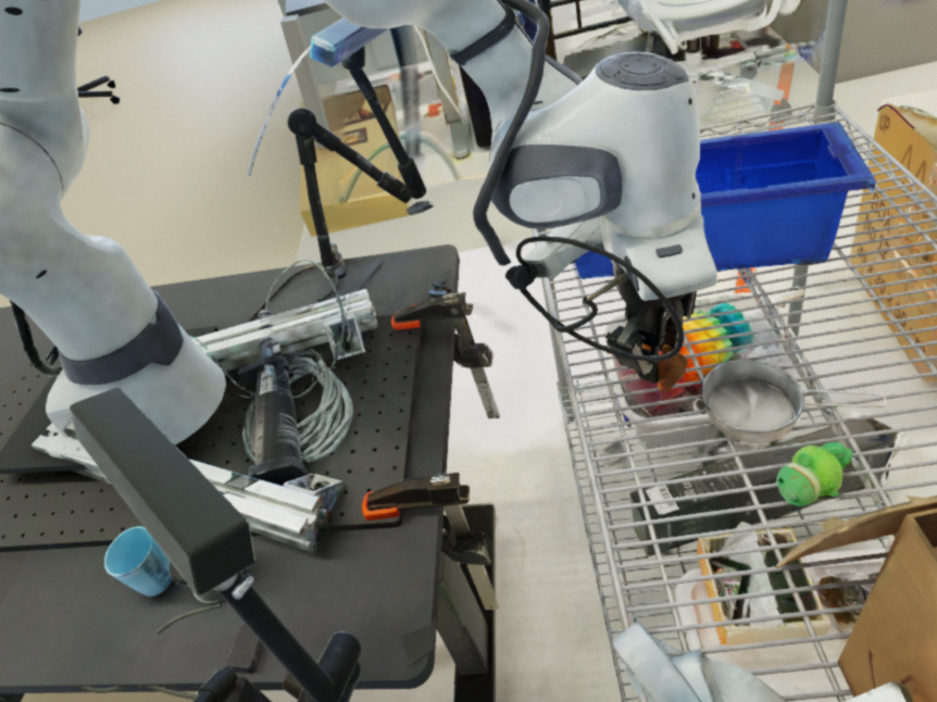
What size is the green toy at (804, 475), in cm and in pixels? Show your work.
Real size ≈ 7.4 cm
Edges: (777, 484), (849, 462)
Size in pixels = √((849 − 777)² + (484 − 462)²) = 75 px
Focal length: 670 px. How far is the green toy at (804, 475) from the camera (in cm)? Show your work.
Distance = focal length × real size ÷ size in pixels = 670 × 7.4 ÷ 75 = 66.1 cm
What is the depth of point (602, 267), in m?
0.919
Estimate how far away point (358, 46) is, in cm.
84.7
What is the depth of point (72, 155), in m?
0.641
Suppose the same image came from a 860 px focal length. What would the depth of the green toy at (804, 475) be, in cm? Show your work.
Distance = focal length × real size ÷ size in pixels = 860 × 7.4 ÷ 75 = 84.9 cm
